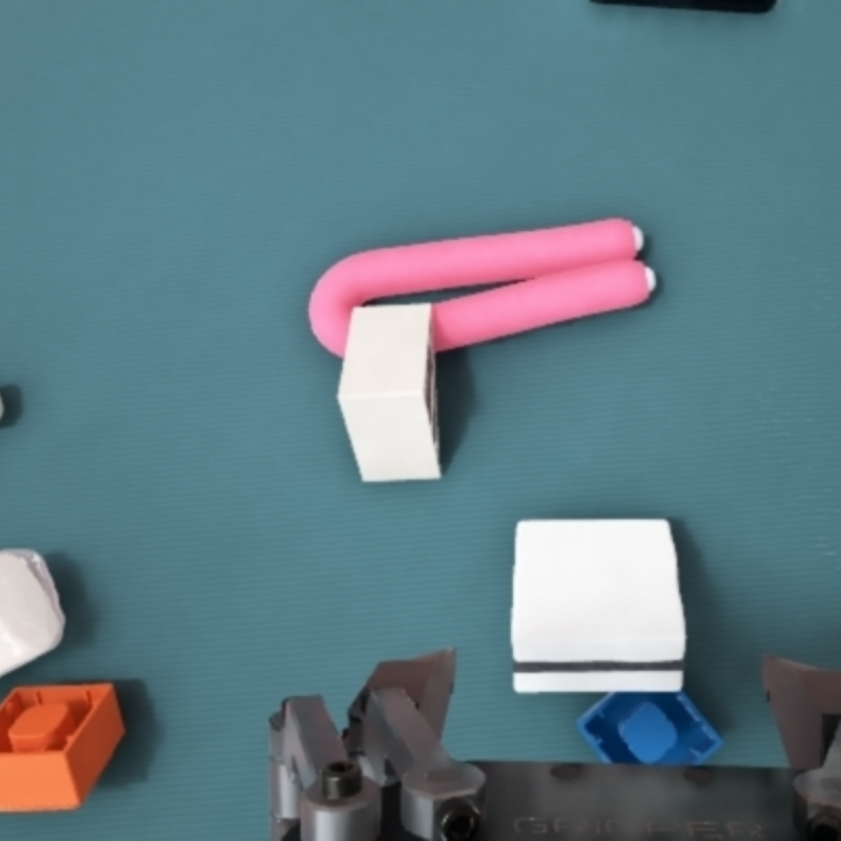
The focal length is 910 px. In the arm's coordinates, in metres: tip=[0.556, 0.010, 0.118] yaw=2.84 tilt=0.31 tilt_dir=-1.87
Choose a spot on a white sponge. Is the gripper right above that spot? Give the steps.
White sponge: at (587, 585)
Where the gripper would land: (602, 652)
Gap right in the image ~ -0.004 m
Gap up in the image ~ 0.020 m
Image right, in the arm's axes = (cos(yaw), sin(yaw)) = (cos(2.84), sin(2.84)) = (-0.955, 0.297)
Image up, in the arm's axes = (-sin(yaw), cos(yaw)) = (-0.297, -0.955)
Move = gap right * image right + gap up * image up = -0.004 * (-0.955, 0.297) + 0.020 * (-0.297, -0.955) = (-0.002, -0.020) m
Target = tip + move = (0.556, 0.010) + (-0.002, -0.020) = (0.554, -0.010) m
Length of the move = sqrt((-0.002)**2 + (-0.020)**2) = 0.02010 m
Lined up (within 0.02 m)? 0.02010 >= 0.02, so no
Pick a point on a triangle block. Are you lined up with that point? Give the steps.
Triangle block: at (383, 425)
Where the gripper would land: (602, 652)
Gap right in the image ~ -0.072 m
Gap up in the image ~ 0.071 m
Image right, in the arm's axes = (cos(yaw), sin(yaw)) = (cos(2.84), sin(2.84)) = (-0.955, 0.297)
Image up, in the arm's axes = (-sin(yaw), cos(yaw)) = (-0.297, -0.955)
Move = gap right * image right + gap up * image up = -0.072 * (-0.955, 0.297) + 0.071 * (-0.297, -0.955) = (0.048, -0.089) m
Target = tip + move = (0.556, 0.010) + (0.048, -0.089) = (0.604, -0.079) m
Length of the move = sqrt(0.048**2 + (-0.089)**2) = 0.101 m
Lined up (within 0.02 m)? 0.101 >= 0.02, so no
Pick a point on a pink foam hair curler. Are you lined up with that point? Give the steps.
Pink foam hair curler: at (591, 263)
Where the gripper would land: (602, 652)
Gap right in the image ~ -0.004 m
Gap up in the image ~ 0.136 m
Image right, in the arm's axes = (cos(yaw), sin(yaw)) = (cos(2.84), sin(2.84)) = (-0.955, 0.297)
Image up, in the arm's axes = (-sin(yaw), cos(yaw)) = (-0.297, -0.955)
Move = gap right * image right + gap up * image up = -0.004 * (-0.955, 0.297) + 0.136 * (-0.297, -0.955) = (-0.037, -0.131) m
Target = tip + move = (0.556, 0.010) + (-0.037, -0.131) = (0.519, -0.121) m
Length of the move = sqrt((-0.037)**2 + (-0.131)**2) = 0.136 m
Lined up (within 0.02 m)? 0.136 >= 0.02, so no
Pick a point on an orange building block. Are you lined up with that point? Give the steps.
Orange building block: at (9, 774)
Where the gripper would land: (602, 652)
Gap right in the image ~ -0.173 m
Gap up in the image ~ -0.038 m
Image right, in the arm's axes = (cos(yaw), sin(yaw)) = (cos(2.84), sin(2.84)) = (-0.955, 0.297)
Image up, in the arm's axes = (-sin(yaw), cos(yaw)) = (-0.297, -0.955)
Move = gap right * image right + gap up * image up = -0.173 * (-0.955, 0.297) + (-0.038) * (-0.297, -0.955) = (0.177, -0.015) m
Target = tip + move = (0.556, 0.010) + (0.177, -0.015) = (0.733, -0.005) m
Length of the move = sqrt(0.177**2 + (-0.015)**2) = 0.178 m
Lined up (within 0.02 m)? 0.178 >= 0.02, so no
